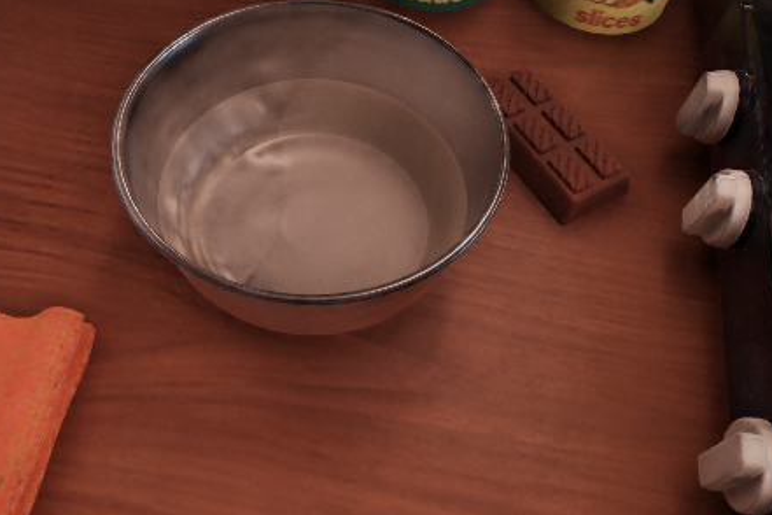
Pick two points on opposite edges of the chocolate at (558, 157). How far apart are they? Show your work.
Real size ≈ 6.5 cm
Endpoints: (491, 80), (600, 206)
Size in the image = sqrt((600 - 491)^2 + (206 - 80)^2) = 167 px
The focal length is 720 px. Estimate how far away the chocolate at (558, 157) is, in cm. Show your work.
Depth = focal length * real size / size in the image = 720 * 6.5 / 167 = 28.0 cm
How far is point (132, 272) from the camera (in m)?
0.247
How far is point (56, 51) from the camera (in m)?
0.296
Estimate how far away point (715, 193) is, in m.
0.236
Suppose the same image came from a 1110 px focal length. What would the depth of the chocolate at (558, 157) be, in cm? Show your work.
Depth = focal length * real size / size in the image = 1110 * 6.5 / 167 = 43.2 cm
